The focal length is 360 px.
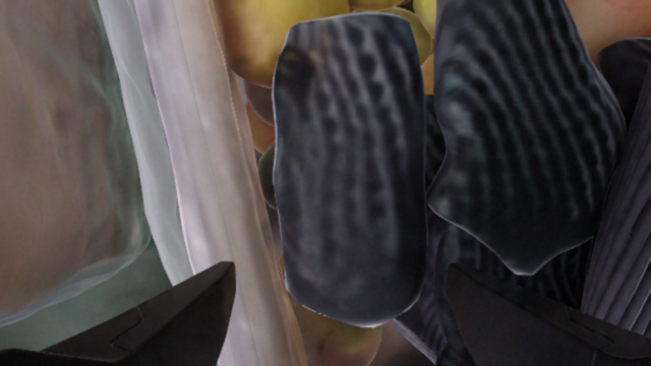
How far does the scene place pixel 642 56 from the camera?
0.164 m

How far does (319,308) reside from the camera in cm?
12.5

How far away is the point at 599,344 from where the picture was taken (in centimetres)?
6.1

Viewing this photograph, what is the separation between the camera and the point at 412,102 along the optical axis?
117 mm

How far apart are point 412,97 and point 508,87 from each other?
28mm

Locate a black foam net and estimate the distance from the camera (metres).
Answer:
(501, 115), 0.109 metres

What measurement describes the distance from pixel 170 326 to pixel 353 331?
0.527 ft

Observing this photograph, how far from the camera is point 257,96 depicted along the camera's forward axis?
10.11 inches

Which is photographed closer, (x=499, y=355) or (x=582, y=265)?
(x=499, y=355)

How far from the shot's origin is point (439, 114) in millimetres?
115

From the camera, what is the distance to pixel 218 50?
139 mm

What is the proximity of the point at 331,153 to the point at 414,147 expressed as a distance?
2.7 centimetres

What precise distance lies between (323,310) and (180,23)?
0.116 metres

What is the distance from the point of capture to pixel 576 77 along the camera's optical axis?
0.371 ft

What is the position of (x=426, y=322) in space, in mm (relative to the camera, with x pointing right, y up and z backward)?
(48, -66, -171)

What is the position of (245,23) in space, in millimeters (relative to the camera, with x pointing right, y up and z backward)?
(-37, 74, -168)

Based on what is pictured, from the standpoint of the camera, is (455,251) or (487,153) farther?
(455,251)
